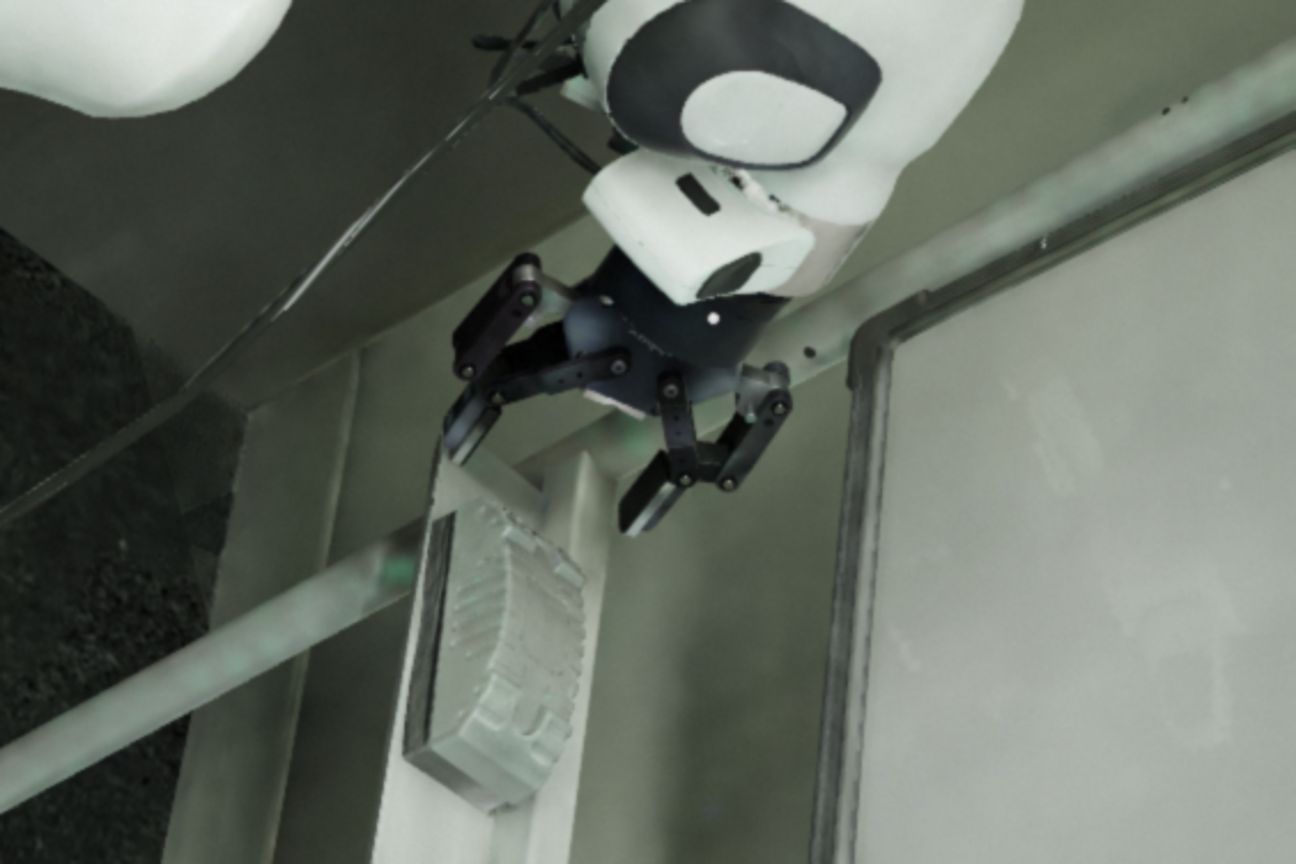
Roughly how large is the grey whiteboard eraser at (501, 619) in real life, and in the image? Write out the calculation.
Physical size ≈ 13.6 cm
Edges: (477, 808), (516, 514)
Apparent size = √((516 − 477)² + (808 − 514)²) = 297 px
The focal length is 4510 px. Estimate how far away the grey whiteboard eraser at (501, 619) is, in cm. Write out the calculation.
Distance = focal length × physical size ÷ apparent size = 4510 × 13.6 ÷ 297 = 206.5 cm
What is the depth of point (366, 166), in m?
2.90
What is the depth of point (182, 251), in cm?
298.1
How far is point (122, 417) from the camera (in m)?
2.99
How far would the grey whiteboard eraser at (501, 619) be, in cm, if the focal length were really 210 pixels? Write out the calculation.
Distance = focal length × physical size ÷ apparent size = 210 × 13.6 ÷ 297 = 9.6 cm
